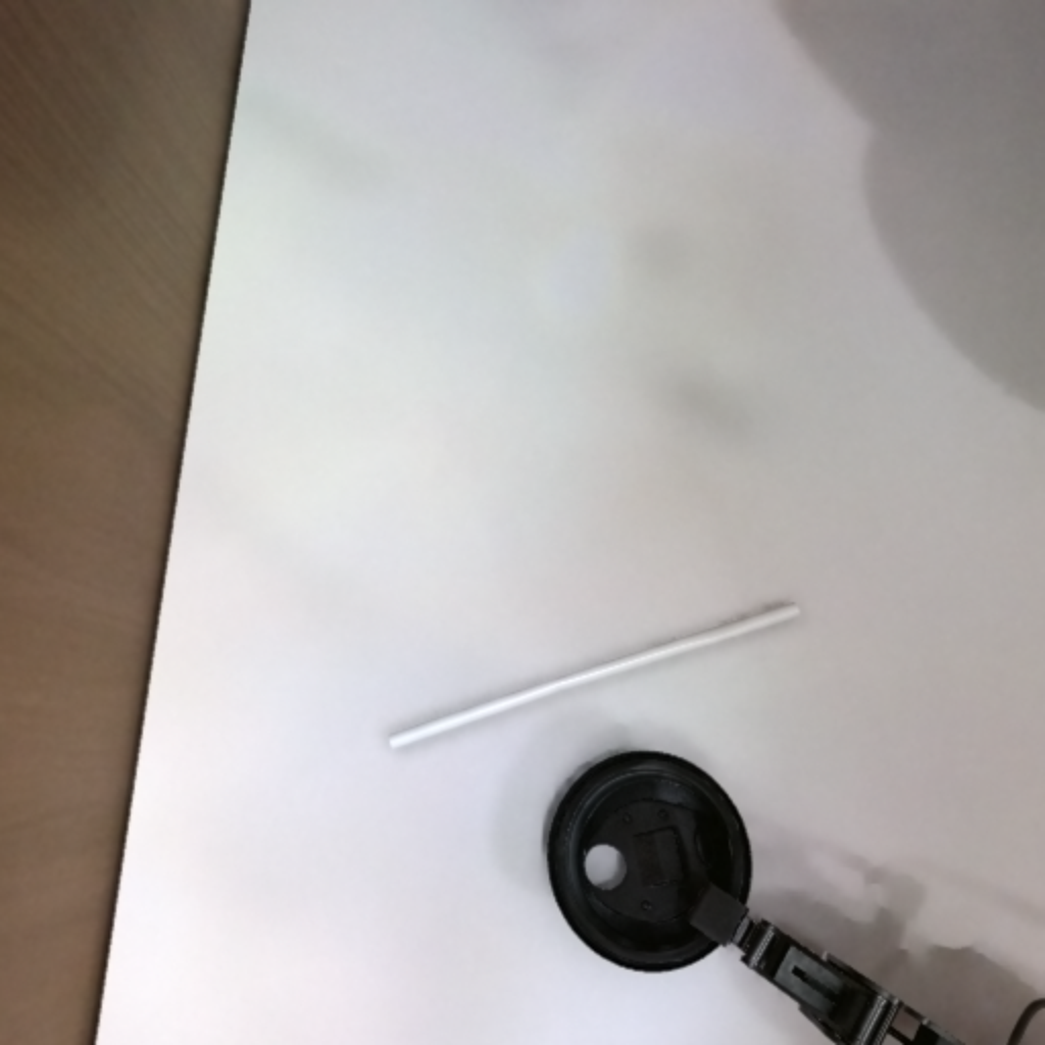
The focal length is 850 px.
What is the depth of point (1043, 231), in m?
0.477
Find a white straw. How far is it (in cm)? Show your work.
Position in the image: (745, 623)
Opposite edges: (390, 741), (797, 607)
Span in the image = sqrt((797 - 390)^2 + (741 - 607)^2) = 428 px
Actual span: about 21.4 cm
Depth = focal length * actual span / span in the image = 850 * 21.4 / 428 = 42.5 cm
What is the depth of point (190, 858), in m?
0.419
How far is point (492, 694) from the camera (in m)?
0.431
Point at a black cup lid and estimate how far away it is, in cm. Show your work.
Position in the image: (684, 837)
Opposite edges: (546, 862), (753, 862)
Span in the image = 753 - 546 = 207 px
Actual span: about 9.2 cm
Depth = focal length * actual span / span in the image = 850 * 9.2 / 207 = 37.8 cm
